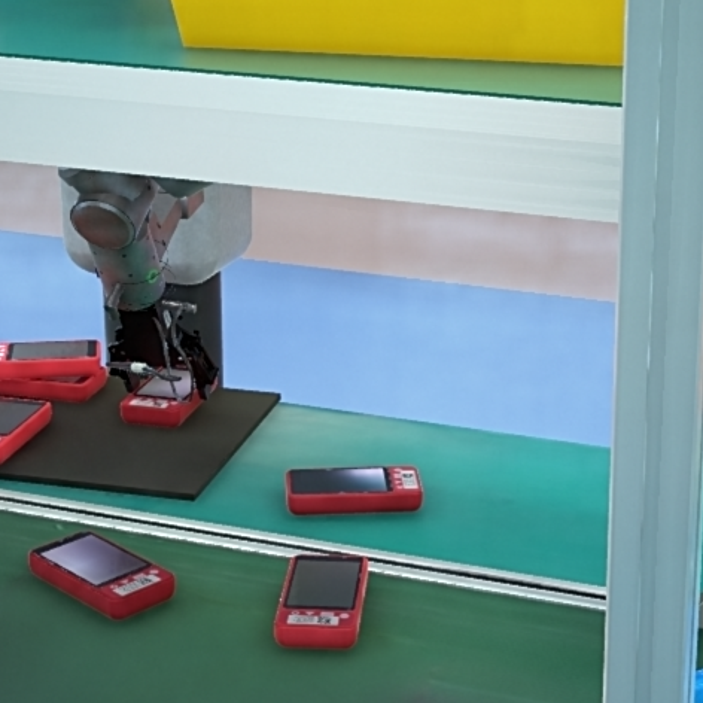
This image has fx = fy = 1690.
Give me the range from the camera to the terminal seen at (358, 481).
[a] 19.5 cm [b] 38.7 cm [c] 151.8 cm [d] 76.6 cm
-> [c] 151.8 cm
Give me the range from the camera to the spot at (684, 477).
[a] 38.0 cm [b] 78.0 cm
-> [b] 78.0 cm
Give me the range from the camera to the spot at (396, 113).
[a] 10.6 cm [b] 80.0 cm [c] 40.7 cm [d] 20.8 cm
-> [b] 80.0 cm
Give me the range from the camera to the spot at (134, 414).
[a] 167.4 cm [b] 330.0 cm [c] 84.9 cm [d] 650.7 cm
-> [a] 167.4 cm
